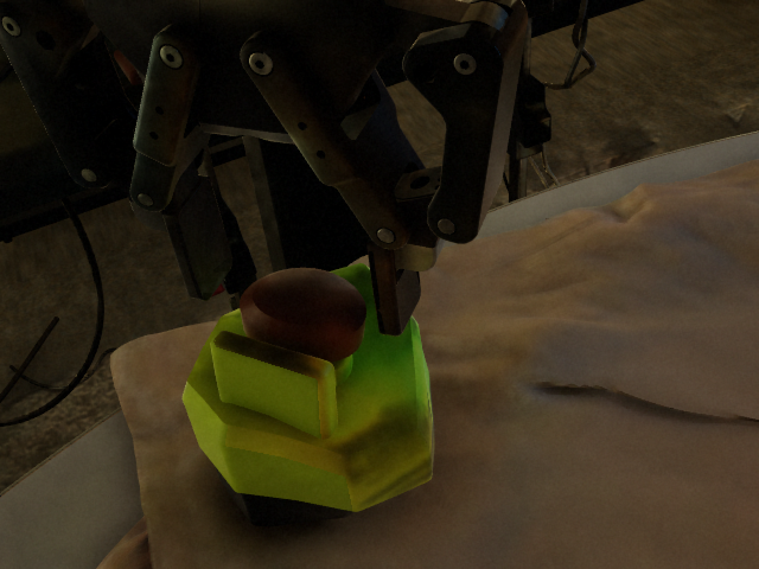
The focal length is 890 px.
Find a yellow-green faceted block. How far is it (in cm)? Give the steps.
Position in the image: (311, 426)
Edge pixels: (191, 421), (427, 368)
Size in pixels = sqrt((427 - 191)^2 + (421 - 368)^2) = 242 px
Actual size ≈ 8.0 cm
Depth = focal length * actual size / size in pixels = 890 * 8.0 / 242 = 29.4 cm
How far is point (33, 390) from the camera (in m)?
1.383
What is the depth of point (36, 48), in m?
0.236
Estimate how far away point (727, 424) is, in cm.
33.8
